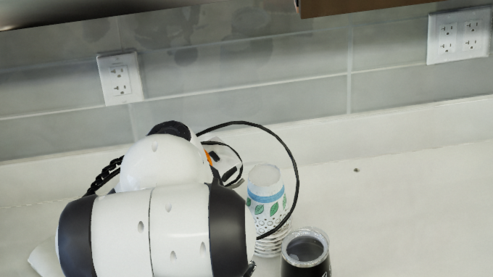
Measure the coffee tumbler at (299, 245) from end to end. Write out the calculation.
Actual span ≈ 8.1 cm
Edge pixels: (281, 245), (329, 245)
Span in the image = 329 - 281 = 48 px
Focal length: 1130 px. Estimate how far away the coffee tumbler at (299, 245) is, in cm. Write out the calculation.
Depth = focal length · actual span / span in the image = 1130 · 8.1 / 48 = 190.7 cm
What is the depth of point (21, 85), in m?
1.982
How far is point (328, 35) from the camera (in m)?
2.014
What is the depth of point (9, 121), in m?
2.031
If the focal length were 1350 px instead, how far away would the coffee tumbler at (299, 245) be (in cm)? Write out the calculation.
Depth = focal length · actual span / span in the image = 1350 · 8.1 / 48 = 227.8 cm
